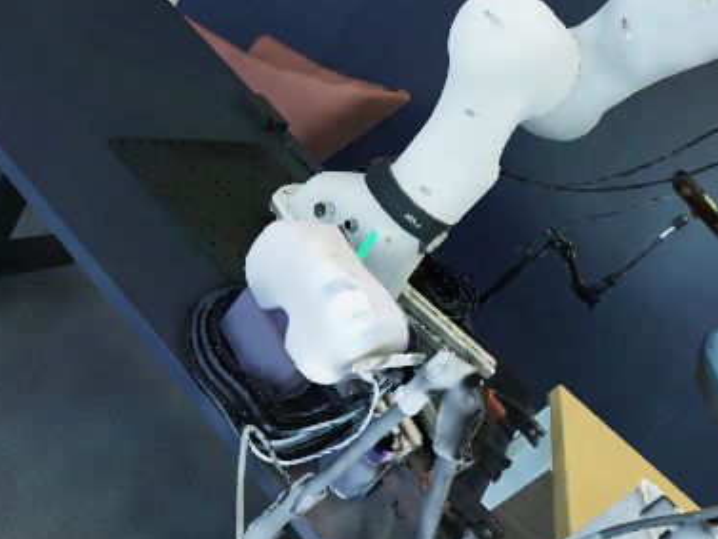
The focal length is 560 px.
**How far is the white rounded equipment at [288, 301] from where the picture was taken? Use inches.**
About 21.9 inches.

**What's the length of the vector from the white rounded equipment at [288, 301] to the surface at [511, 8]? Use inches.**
Just about 13.8 inches.

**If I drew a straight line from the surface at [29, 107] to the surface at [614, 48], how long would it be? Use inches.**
It's about 25.8 inches.

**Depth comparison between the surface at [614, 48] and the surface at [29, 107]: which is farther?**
The surface at [29, 107] is the farther one.

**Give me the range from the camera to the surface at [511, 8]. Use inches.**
The camera is 20.7 inches from the surface at [511, 8].

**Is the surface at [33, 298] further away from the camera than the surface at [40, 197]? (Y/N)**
Y

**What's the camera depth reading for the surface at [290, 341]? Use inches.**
Roughly 21.8 inches.

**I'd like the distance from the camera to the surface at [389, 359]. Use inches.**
22.3 inches.

